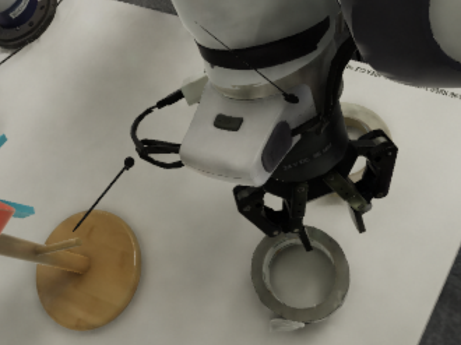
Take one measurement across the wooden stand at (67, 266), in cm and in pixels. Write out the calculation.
Real size ≈ 15.9 cm
Edges: (37, 297), (118, 216)
Apparent size = √((118 - 37)² + (297 - 216)²) = 115 px
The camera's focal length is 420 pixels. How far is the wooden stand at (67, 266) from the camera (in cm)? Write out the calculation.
Depth = focal length · real size / apparent size = 420 · 15.9 / 115 = 58.1 cm
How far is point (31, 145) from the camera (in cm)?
71.2
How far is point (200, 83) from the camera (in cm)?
37.3
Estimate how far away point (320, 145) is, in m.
0.298
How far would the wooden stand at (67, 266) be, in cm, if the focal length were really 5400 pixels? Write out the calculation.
Depth = focal length · real size / apparent size = 5400 · 15.9 / 115 = 746.6 cm
